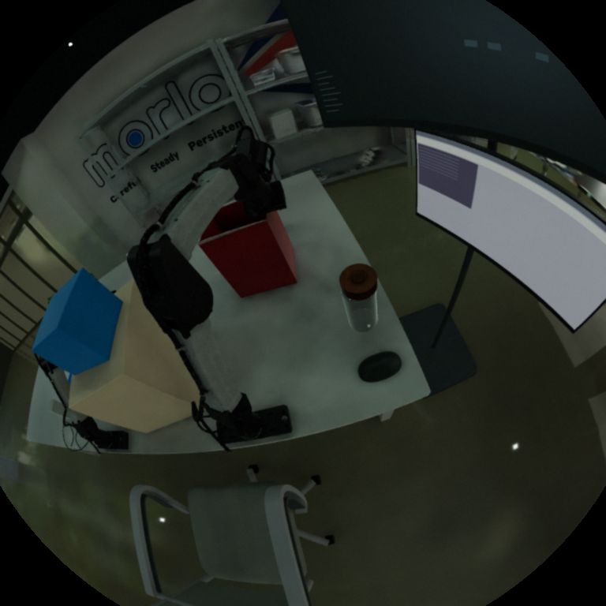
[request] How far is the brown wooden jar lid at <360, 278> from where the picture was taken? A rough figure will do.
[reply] 49 centimetres or so.
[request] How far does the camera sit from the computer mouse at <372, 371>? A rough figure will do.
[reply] Estimated at 52 centimetres.
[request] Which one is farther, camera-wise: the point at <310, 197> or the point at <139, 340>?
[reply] The point at <310, 197> is further away.
